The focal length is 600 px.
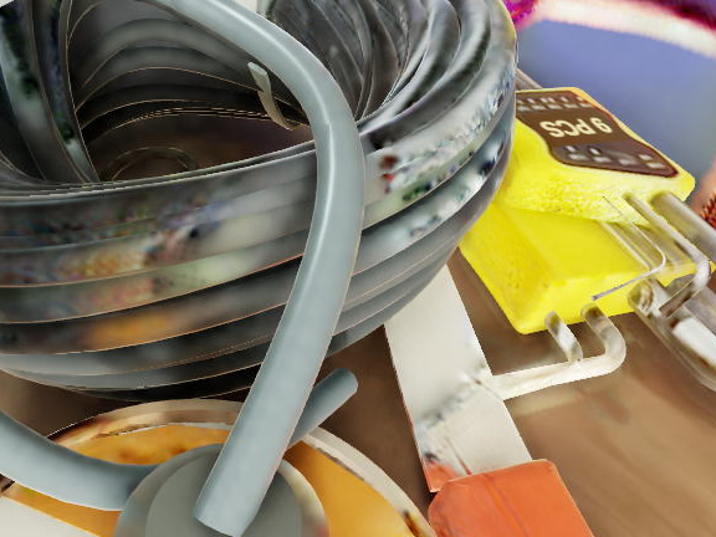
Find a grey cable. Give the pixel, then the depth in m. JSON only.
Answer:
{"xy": [281, 380], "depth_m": 0.040}

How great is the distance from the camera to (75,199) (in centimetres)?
5.4

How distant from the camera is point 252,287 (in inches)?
2.38

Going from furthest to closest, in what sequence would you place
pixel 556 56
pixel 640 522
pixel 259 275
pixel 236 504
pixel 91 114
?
1. pixel 556 56
2. pixel 91 114
3. pixel 640 522
4. pixel 259 275
5. pixel 236 504

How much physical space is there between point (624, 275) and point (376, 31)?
6.4 cm

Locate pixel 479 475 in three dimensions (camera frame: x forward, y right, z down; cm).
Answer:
(7.9, 1.6, 2.7)

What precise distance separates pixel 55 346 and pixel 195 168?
7.5 cm

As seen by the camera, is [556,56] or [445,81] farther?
[556,56]

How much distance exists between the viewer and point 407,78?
0.250 feet

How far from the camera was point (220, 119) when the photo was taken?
14.9 centimetres

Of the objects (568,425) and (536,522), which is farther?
(568,425)

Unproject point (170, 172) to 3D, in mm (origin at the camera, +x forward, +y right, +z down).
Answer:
(131, -41, -21)

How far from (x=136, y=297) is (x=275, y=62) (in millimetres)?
27

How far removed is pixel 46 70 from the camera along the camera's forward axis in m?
0.087

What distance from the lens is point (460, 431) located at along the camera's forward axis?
0.089m

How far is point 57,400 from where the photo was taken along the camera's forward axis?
0.288ft

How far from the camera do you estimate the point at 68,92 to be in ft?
0.306

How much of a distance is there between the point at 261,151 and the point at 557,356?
0.081 m
